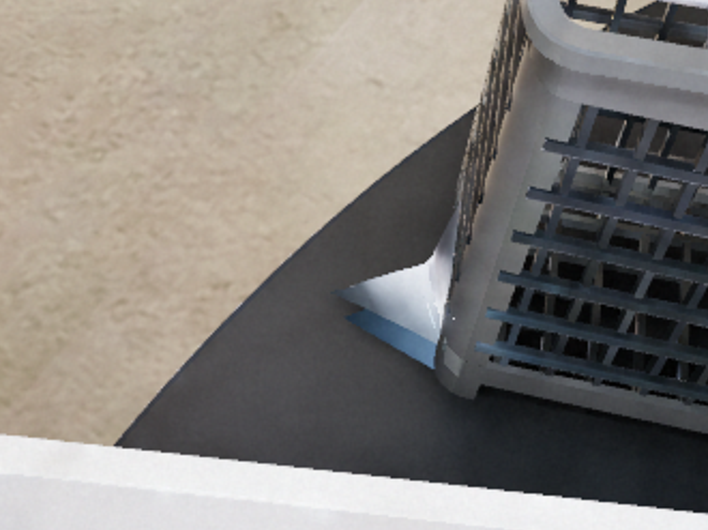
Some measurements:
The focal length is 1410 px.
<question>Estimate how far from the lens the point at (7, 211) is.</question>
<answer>Roughly 4.1 feet.</answer>
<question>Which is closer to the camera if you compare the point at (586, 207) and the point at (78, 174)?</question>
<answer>The point at (586, 207).</answer>
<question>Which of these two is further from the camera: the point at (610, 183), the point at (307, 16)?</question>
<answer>The point at (307, 16).</answer>
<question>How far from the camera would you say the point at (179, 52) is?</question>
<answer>Roughly 4.6 feet.</answer>
